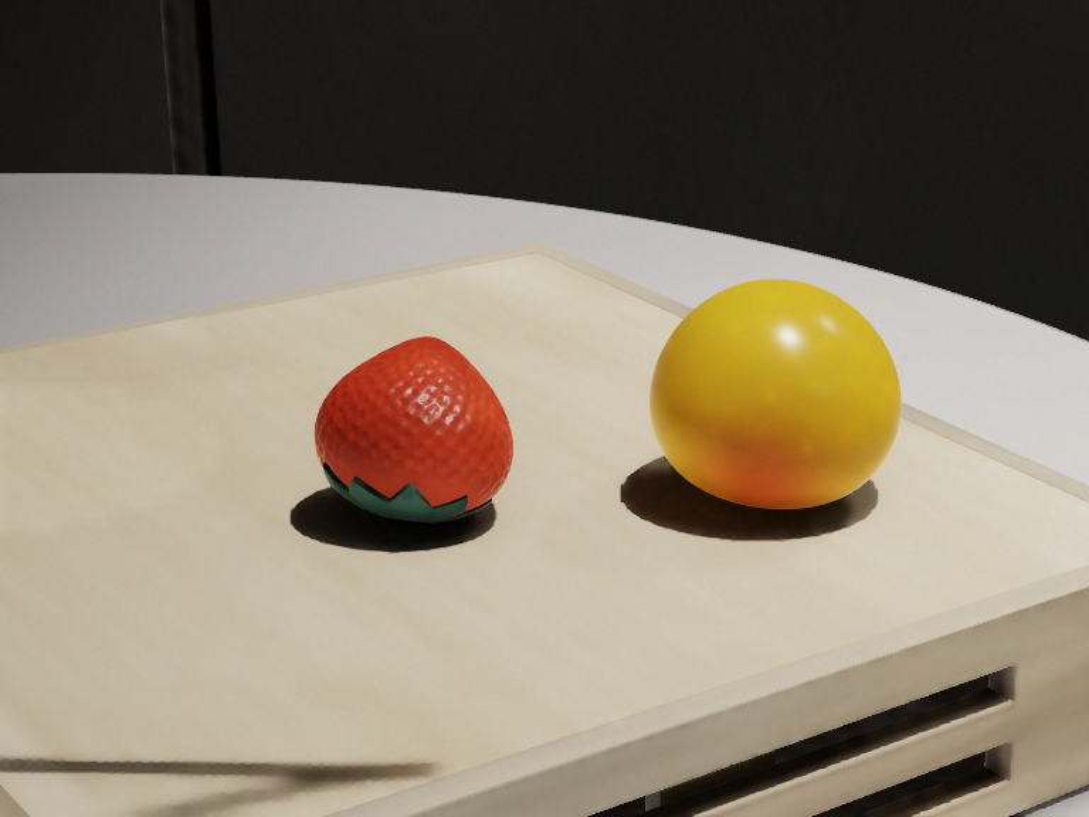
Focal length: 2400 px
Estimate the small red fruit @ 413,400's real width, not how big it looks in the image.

The physical width of the small red fruit @ 413,400 comes out to 44 mm.

